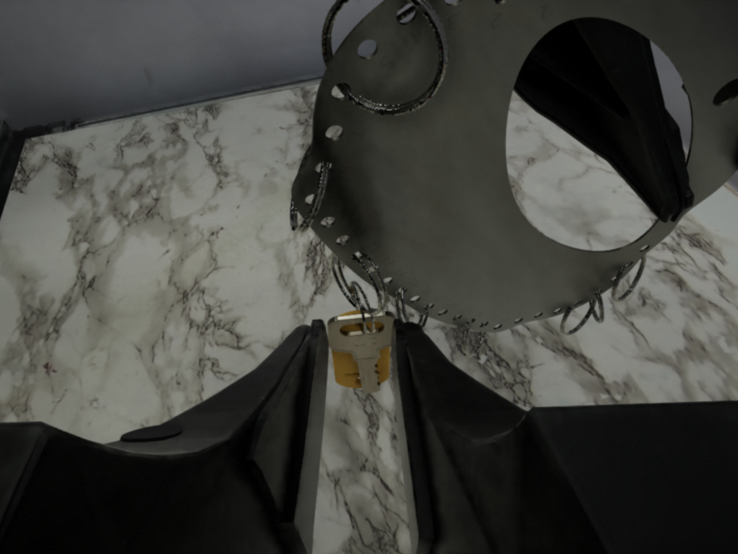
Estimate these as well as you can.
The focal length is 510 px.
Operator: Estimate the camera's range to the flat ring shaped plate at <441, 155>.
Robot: 12.2 cm
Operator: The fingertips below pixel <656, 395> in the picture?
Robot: no
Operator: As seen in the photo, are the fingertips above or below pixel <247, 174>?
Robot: below
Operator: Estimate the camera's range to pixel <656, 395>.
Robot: 35.6 cm
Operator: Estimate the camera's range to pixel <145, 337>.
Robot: 41.2 cm
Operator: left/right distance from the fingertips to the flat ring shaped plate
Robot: 2.1 cm to the right
